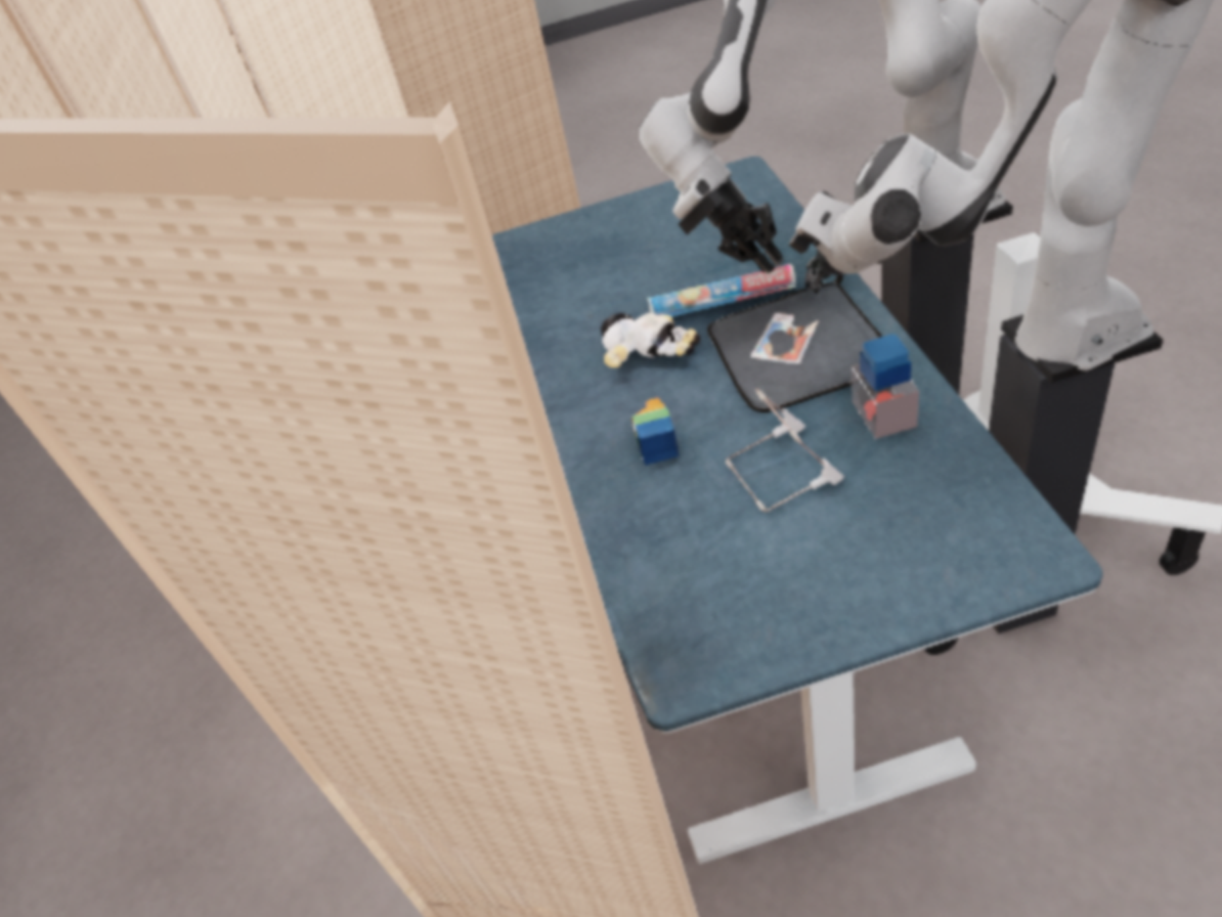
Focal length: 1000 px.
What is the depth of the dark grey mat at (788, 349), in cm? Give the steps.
True span ≈ 28.8 cm
Edge pixels: (727, 372), (869, 321)
Span in the image = √((869 − 727)² + (372 − 321)²) = 151 px
Depth = focal length × true span ÷ span in the image = 1000 × 28.8 ÷ 151 = 190.7 cm
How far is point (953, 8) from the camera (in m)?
1.825
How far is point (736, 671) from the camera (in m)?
1.436
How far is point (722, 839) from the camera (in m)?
2.020
